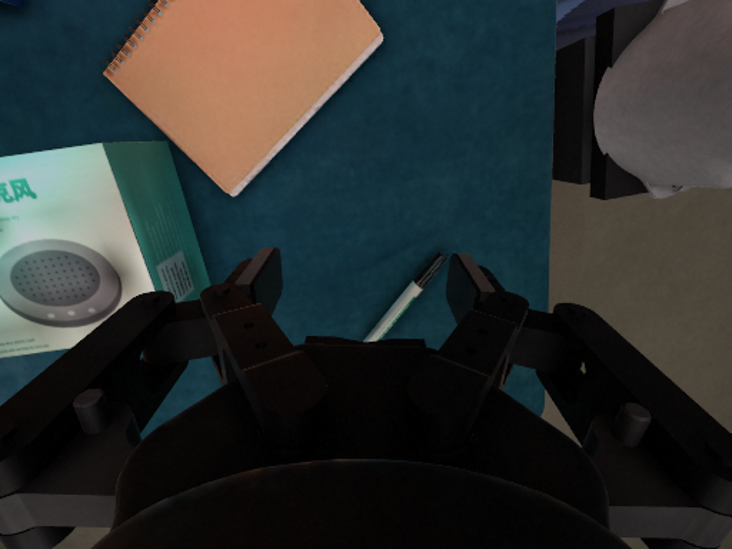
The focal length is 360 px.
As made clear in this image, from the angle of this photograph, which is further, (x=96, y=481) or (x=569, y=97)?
(x=569, y=97)

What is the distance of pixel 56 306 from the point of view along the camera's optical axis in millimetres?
312

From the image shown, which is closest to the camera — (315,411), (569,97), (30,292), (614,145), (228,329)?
(315,411)

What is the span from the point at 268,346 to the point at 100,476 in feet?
0.116

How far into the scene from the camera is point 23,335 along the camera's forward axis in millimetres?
320

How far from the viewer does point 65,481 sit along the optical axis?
0.204ft

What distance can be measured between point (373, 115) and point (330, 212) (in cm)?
10.7

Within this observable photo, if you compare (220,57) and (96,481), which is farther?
(220,57)

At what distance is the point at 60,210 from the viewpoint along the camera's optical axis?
285mm

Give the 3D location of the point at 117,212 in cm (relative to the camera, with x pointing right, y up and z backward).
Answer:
(-19.8, 5.0, -28.7)

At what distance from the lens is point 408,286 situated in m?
0.415

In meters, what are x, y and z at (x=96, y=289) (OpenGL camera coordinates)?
(-0.231, -0.013, -0.308)

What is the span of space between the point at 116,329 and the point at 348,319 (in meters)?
0.350

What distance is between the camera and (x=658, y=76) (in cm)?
28.9

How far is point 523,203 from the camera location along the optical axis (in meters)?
0.395

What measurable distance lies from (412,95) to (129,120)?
0.916ft

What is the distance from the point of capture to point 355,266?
412 millimetres
